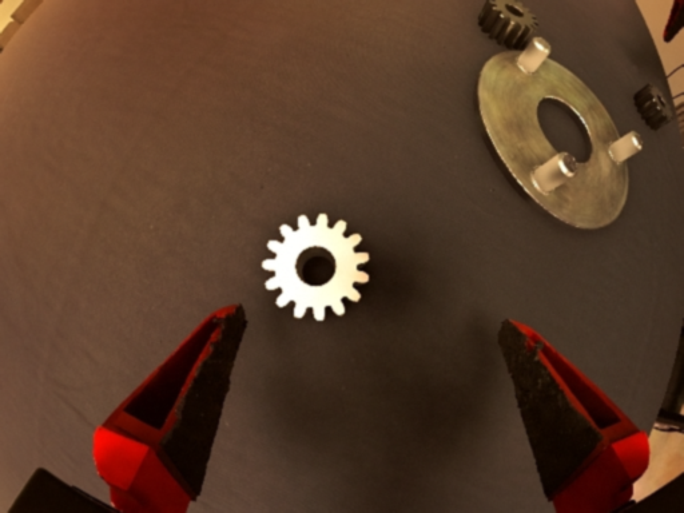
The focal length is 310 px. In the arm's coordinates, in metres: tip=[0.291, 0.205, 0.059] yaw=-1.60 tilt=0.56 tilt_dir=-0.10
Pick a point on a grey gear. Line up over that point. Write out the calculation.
Grey gear: at (342, 262)
Where the gripper would land: (366, 325)
Gap right in the picture ~ -0.014 m
Gap up in the picture ~ 0.025 m
Picture right, in the arm's axes = (cos(yaw), sin(yaw)) = (cos(-1.60), sin(-1.60)) = (-0.029, -1.000)
Picture up, in the arm's axes = (-sin(yaw), cos(yaw)) = (1.000, -0.029)
Move = gap right * picture right + gap up * picture up = -0.014 * (-0.029, -1.000) + 0.025 * (1.000, -0.029) = (0.025, 0.013) m
New position = tip + move = (0.291, 0.205) + (0.025, 0.013) = (0.316, 0.218) m
Length of the move = sqrt(0.025**2 + 0.013**2) = 0.028 m
Lined up before moving (within 0.02 m)? 0.028 >= 0.02, so no
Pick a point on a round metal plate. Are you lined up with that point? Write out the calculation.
Round metal plate: at (601, 186)
Where the gripper would land: (366, 325)
Gap right in the picture ~ 0.155 m
Gap up in the picture ~ 0.088 m
Picture right, in the arm's axes = (cos(yaw), sin(yaw)) = (cos(-1.60), sin(-1.60)) = (-0.029, -1.000)
Picture up, in the arm's axes = (-sin(yaw), cos(yaw)) = (1.000, -0.029)
Move = gap right * picture right + gap up * picture up = 0.155 * (-0.029, -1.000) + 0.088 * (1.000, -0.029) = (0.084, -0.158) m
New position = tip + move = (0.291, 0.205) + (0.084, -0.158) = (0.375, 0.047) m
Length of the move = sqrt(0.084**2 + (-0.158)**2) = 0.179 m
Lined up (within 0.02 m)? 0.179 >= 0.02, so no
